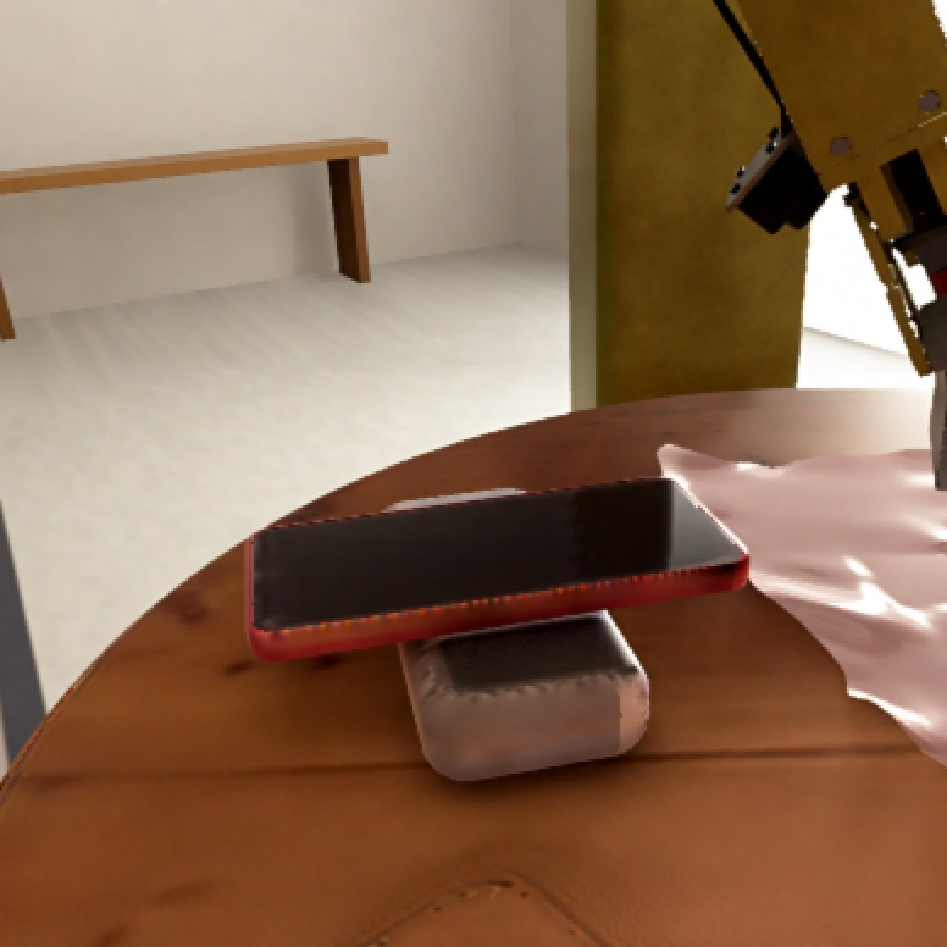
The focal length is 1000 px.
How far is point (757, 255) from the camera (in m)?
0.639
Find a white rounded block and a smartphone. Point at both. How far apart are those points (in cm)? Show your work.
White rounded block: pixel (601, 701), depth ≈ 29.1 cm
Smartphone: pixel (648, 562), depth ≈ 33.1 cm
Offset in the image plane ≈ 4.4 cm
Depth offset = 33.1 - 29.1 = 4.0 cm
Straight-line distance = √(offset in the image plane² + depth offset²) = √(4.4² + 4.0²) = 5.9 cm
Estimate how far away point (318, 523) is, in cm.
37.0
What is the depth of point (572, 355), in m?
0.776
